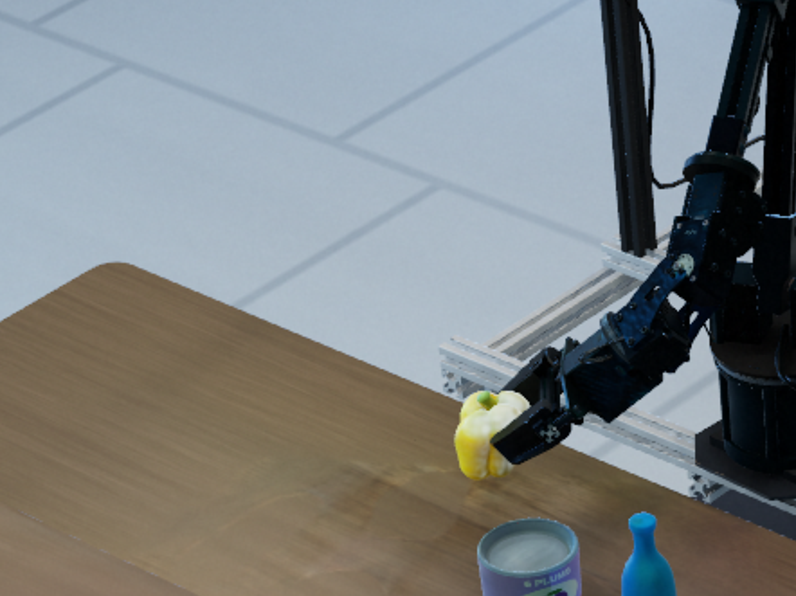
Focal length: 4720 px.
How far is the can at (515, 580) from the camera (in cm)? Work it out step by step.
Physical size ≈ 6.4 cm
Edge pixels: (480, 583), (579, 577)
Size in the image = √((579 − 480)² + (583 − 577)²) = 99 px
Depth = focal length × physical size / size in the image = 4720 × 6.4 / 99 = 305.1 cm
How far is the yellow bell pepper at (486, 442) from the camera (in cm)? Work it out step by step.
Physical size ≈ 6.0 cm
Edge pixels: (477, 480), (499, 392)
Size in the image = √((499 − 477)² + (480 − 392)²) = 91 px
Depth = focal length × physical size / size in the image = 4720 × 6.0 / 91 = 311.2 cm
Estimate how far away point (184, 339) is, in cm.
344.0
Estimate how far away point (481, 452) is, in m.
3.096
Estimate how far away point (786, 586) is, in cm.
309.4
